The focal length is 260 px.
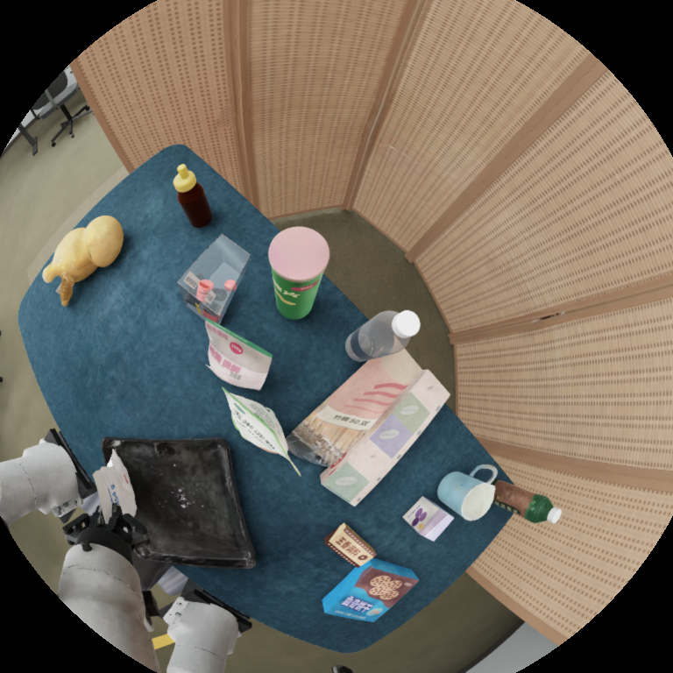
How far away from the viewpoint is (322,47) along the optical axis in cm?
42.4

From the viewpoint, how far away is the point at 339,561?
0.414 meters

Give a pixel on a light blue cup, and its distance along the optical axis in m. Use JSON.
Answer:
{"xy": [472, 495], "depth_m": 0.447}

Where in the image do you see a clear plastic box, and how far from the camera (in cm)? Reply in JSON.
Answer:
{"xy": [217, 266], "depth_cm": 39.8}

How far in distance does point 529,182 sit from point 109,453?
129.8 centimetres

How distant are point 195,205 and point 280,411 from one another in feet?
1.367

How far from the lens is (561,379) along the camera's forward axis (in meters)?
0.655

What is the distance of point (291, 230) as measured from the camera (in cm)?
29.2

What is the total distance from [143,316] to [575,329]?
1185 millimetres

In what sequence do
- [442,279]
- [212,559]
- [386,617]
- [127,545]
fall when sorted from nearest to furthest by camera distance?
[127,545] < [212,559] < [386,617] < [442,279]

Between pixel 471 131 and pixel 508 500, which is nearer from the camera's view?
pixel 508 500

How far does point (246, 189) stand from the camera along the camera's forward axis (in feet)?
3.186

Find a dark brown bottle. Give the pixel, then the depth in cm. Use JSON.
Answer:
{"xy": [201, 213], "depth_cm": 43.3}

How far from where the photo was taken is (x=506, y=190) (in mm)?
662

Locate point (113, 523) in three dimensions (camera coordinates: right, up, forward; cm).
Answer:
(-29.0, -24.3, 18.9)

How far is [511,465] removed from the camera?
79.7 centimetres

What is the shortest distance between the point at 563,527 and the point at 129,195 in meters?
1.521

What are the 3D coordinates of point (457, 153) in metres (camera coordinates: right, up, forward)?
(0.428, 0.644, 0.701)

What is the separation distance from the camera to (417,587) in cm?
42.5

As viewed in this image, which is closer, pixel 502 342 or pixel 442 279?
pixel 502 342
